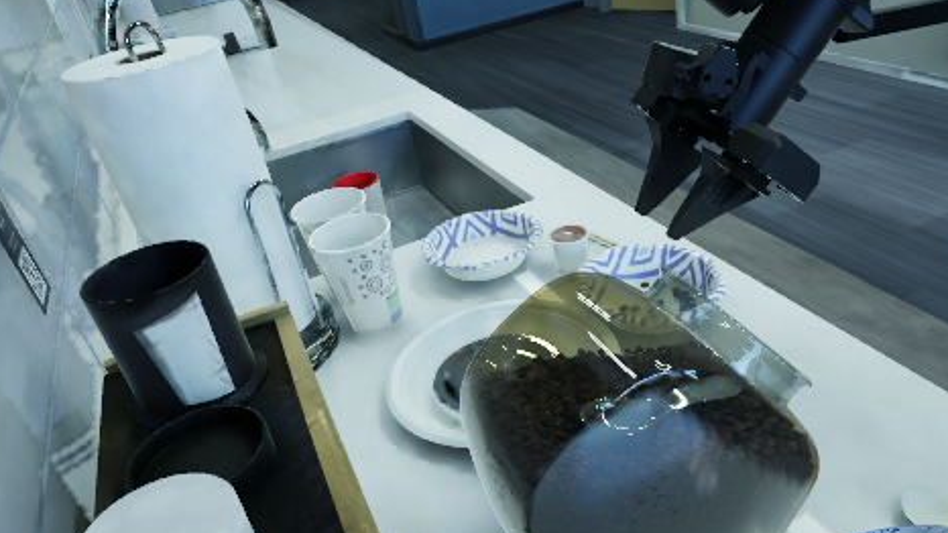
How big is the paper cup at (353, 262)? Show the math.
True span: about 13.2 cm
Endpoints: (347, 215), (364, 333)
Span in the image = sqrt((364 - 347)^2 + (333 - 215)^2) = 119 px
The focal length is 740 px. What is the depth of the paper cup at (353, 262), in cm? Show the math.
Depth = focal length * true span / span in the image = 740 * 13.2 / 119 = 82.1 cm
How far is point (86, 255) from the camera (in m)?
0.687
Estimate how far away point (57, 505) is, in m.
0.382
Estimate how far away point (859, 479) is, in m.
0.553
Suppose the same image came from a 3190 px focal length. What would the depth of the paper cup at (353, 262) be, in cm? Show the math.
Depth = focal length * true span / span in the image = 3190 * 13.2 / 119 = 353.8 cm
